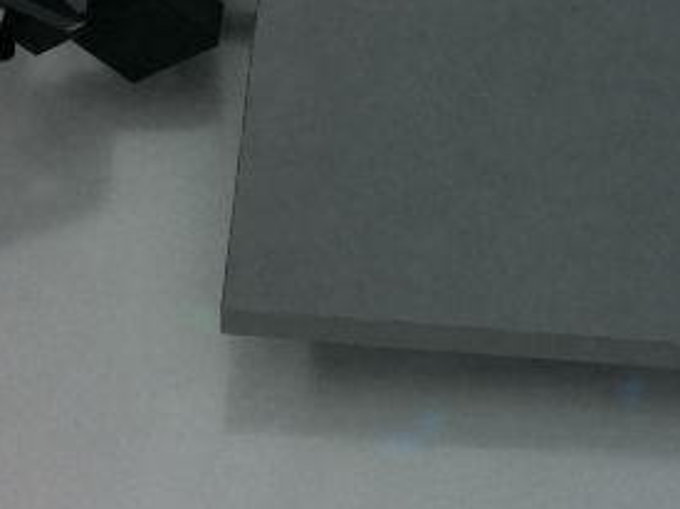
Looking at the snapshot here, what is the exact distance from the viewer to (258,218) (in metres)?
0.22

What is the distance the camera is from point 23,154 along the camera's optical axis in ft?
0.85

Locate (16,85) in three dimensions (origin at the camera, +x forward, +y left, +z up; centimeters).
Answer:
(26.5, 5.0, 2.6)

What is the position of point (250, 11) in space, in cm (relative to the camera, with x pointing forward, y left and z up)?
(27.5, 1.4, 4.0)

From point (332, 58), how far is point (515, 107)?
0.03 m

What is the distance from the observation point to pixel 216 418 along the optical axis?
0.24 meters

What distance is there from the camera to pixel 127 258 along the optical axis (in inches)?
9.84

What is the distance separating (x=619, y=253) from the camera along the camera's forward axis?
8.83 inches

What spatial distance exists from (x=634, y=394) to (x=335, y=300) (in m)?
0.05

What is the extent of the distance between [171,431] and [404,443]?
3.2 cm

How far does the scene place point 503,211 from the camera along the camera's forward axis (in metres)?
0.23

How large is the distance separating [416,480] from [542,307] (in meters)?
0.03

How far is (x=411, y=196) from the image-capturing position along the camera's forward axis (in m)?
0.23

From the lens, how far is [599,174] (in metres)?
0.23

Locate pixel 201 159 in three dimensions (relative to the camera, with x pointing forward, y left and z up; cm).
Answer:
(26.0, 2.1, 1.5)

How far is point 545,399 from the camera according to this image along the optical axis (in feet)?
0.79
